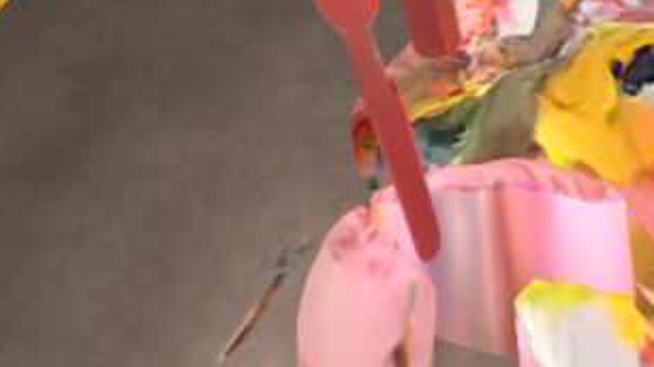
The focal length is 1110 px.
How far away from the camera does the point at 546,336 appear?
1191mm

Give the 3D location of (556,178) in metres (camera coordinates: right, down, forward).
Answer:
(0.248, -0.006, 1.223)

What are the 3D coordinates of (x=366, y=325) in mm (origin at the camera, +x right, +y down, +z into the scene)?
(45, 161, 1277)

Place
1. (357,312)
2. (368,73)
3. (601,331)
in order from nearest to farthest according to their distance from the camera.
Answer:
(368,73)
(601,331)
(357,312)

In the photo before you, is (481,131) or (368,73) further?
(481,131)

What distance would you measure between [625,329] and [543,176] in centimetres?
18.2

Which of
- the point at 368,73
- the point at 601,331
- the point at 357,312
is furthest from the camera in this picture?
the point at 357,312

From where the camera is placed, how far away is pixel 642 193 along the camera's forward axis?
49.01 inches

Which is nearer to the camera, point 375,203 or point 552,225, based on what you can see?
point 552,225

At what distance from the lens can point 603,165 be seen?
1.251 meters

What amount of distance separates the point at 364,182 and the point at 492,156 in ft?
0.654

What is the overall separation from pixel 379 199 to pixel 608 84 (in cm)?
29.6

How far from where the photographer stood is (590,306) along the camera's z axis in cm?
120.6

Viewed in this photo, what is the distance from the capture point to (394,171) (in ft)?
3.796

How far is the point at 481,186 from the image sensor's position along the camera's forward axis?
4.049ft

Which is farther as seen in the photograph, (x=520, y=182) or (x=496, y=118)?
(x=496, y=118)

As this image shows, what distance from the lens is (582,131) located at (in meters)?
1.267

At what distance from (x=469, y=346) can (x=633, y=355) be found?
17.9 cm

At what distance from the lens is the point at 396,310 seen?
4.173 feet

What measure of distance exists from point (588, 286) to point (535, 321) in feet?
0.242

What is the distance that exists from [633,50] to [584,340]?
0.378m

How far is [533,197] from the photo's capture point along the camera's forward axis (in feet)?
3.998

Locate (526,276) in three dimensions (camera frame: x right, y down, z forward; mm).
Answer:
(217, 101, 1234)
